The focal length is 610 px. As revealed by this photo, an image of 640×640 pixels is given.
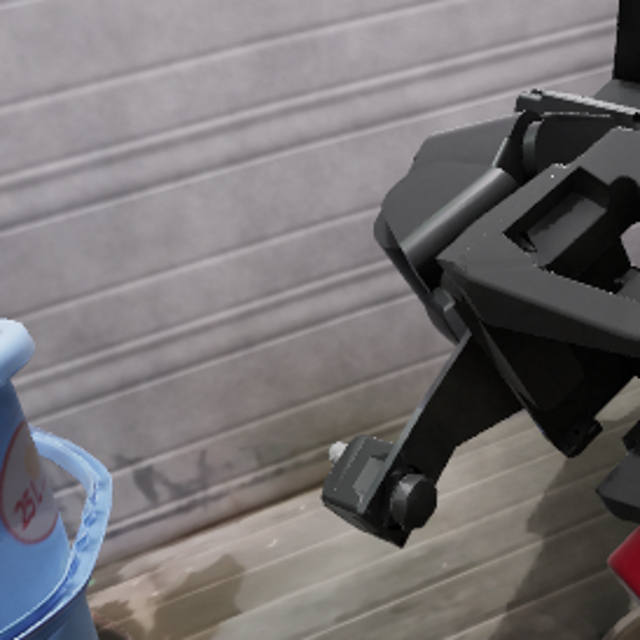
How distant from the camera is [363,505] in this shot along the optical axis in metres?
0.202

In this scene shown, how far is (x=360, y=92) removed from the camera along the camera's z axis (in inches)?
27.20

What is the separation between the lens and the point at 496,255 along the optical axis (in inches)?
5.95

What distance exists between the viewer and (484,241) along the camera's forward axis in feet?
0.510

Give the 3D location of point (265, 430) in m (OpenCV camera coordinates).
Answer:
(-0.048, 0.128, 0.824)

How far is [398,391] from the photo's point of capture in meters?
0.805

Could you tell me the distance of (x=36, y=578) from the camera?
19.26 inches

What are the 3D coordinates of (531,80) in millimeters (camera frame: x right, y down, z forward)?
(257, -293, 678)

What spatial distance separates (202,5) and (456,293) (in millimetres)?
606

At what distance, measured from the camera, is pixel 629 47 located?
464 mm

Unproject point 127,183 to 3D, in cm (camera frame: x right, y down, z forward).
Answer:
(-18.9, -15.6, 73.3)

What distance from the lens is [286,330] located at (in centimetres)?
78.3

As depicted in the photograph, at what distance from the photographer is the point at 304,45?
0.678 meters
